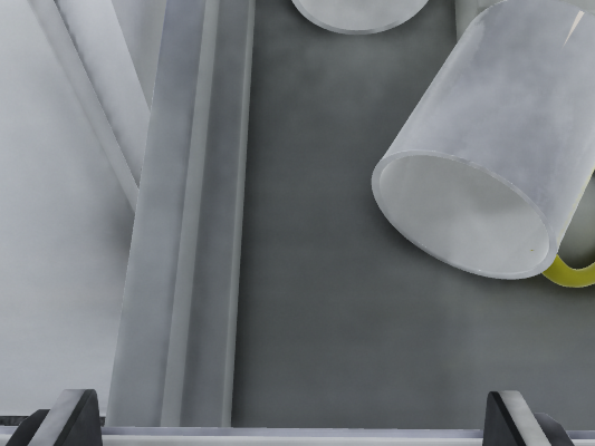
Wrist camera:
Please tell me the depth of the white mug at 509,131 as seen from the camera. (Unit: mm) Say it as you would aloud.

Two hundred forty-four millimetres

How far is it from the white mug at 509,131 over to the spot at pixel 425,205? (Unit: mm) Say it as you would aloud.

Seventy-six millimetres

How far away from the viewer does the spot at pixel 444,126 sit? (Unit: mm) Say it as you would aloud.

Two hundred fifty-two millimetres

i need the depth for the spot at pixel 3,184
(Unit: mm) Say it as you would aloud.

Three hundred thirty-two millimetres

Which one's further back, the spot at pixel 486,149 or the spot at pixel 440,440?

The spot at pixel 486,149

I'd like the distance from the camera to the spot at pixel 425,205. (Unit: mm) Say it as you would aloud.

Three hundred thirteen millimetres

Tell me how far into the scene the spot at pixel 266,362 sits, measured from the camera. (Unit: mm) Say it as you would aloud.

Two hundred eighty-seven millimetres

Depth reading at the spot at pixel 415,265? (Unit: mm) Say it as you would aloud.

Three hundred eight millimetres

